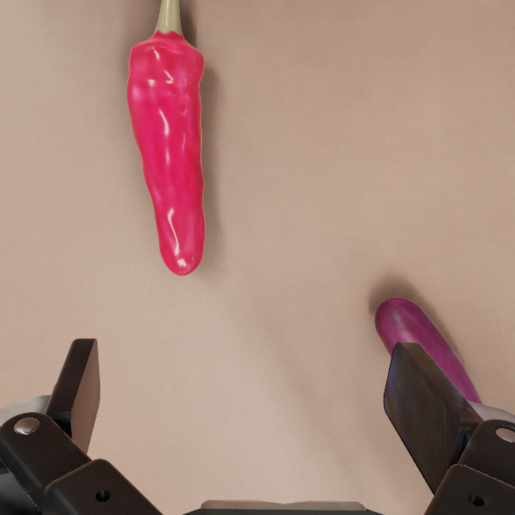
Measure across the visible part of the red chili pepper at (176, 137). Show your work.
Real size ≈ 3.9 cm
Endpoints: (134, 138), (202, 137)
Size in pixels = √((202 - 134)² + (138 - 137)²) = 68 px
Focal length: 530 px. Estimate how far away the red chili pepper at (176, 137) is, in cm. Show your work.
Distance = focal length · real size / size in pixels = 530 · 3.9 / 68 = 30.4 cm
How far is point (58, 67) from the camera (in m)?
0.316
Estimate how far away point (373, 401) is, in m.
0.395
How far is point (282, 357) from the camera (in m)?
0.382
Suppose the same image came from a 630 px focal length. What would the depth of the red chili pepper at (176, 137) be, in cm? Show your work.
Distance = focal length · real size / size in pixels = 630 · 3.9 / 68 = 36.1 cm
